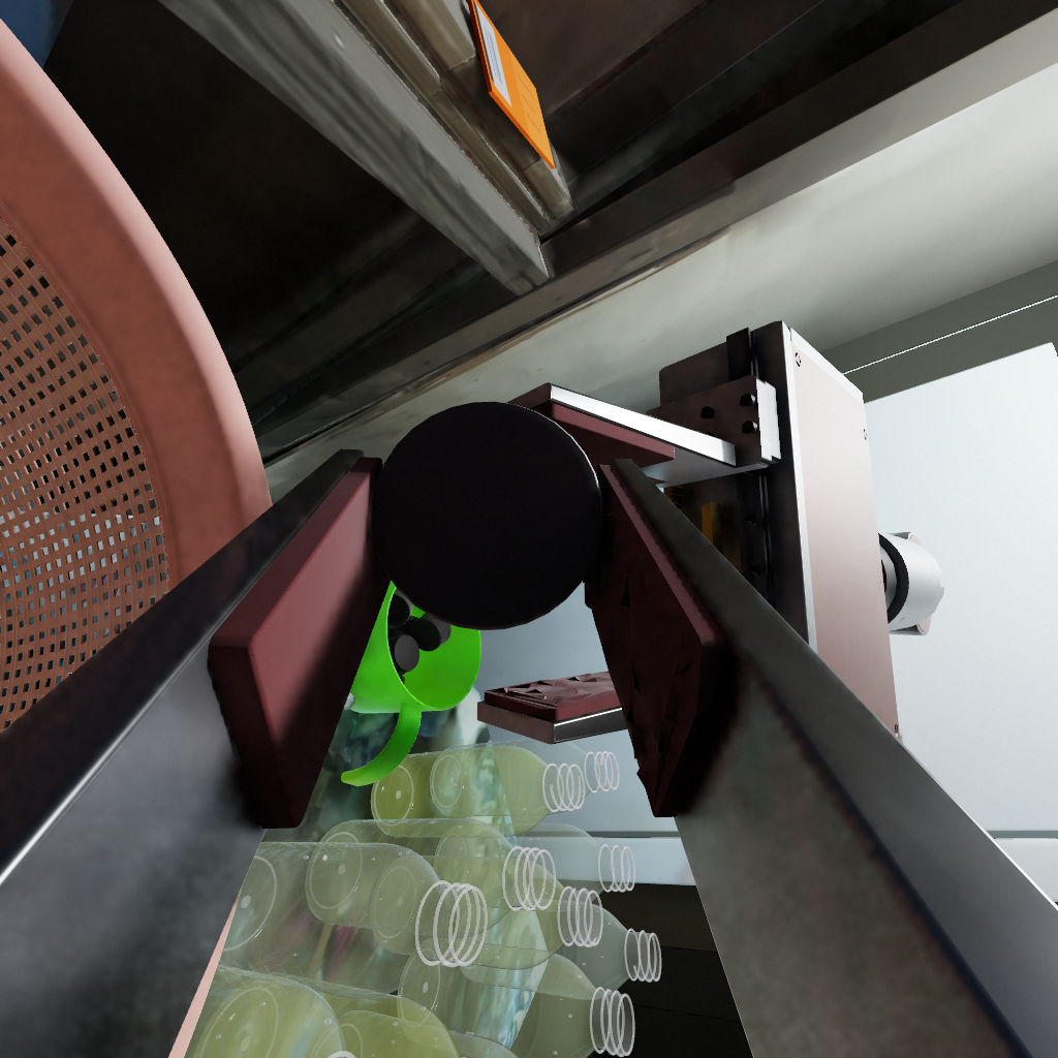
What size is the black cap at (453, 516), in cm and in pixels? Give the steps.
Real span ~ 3.1 cm
Opposite edges: (371, 516), (603, 516)
Span in pixels = 603 - 371 = 232 px
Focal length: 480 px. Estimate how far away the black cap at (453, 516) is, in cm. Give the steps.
Distance = focal length * real span / span in pixels = 480 * 3.1 / 232 = 6.4 cm
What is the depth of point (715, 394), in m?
0.14
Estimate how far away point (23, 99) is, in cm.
12.8
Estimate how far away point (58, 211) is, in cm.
14.1
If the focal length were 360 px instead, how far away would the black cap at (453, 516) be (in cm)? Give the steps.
Distance = focal length * real span / span in pixels = 360 * 3.1 / 232 = 4.8 cm
